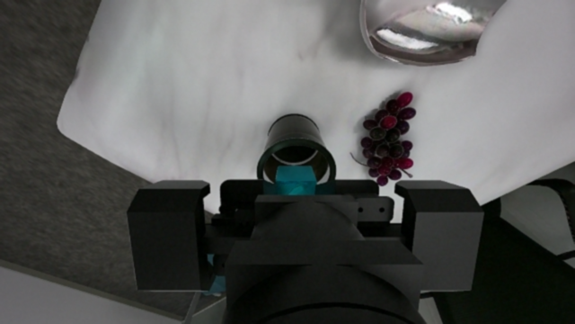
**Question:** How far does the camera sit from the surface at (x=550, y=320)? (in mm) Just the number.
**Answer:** 560

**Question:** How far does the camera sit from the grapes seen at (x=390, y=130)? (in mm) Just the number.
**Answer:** 249

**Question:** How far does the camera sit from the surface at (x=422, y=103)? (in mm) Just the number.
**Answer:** 264

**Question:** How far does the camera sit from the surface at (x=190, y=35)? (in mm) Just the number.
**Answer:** 221

